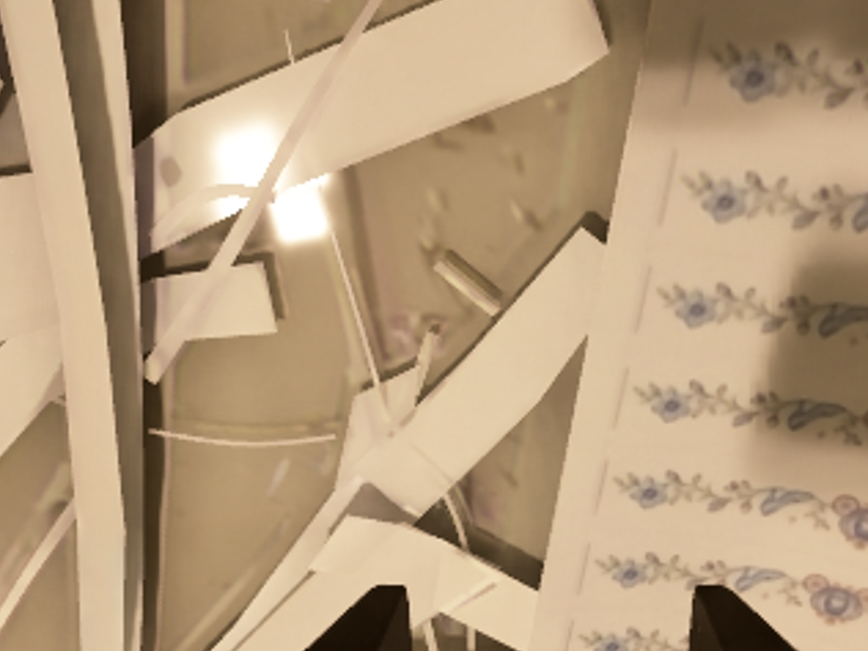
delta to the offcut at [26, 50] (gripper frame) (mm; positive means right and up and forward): -76, 36, 84
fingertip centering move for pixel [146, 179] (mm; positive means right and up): -69, 11
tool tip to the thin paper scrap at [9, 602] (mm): 175
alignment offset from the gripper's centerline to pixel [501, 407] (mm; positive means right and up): -9, -33
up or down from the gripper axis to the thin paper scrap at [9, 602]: down
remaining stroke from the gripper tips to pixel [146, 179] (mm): 102
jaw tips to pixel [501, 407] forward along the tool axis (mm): 101
